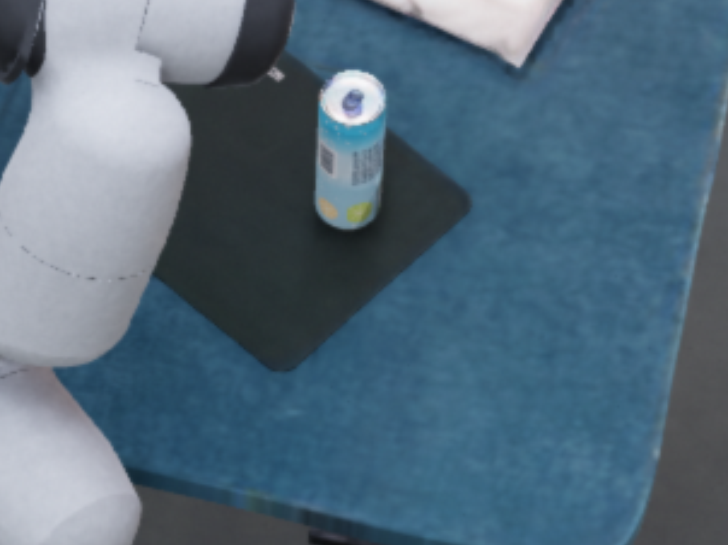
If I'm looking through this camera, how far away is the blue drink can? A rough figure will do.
8 feet
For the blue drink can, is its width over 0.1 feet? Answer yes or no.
yes
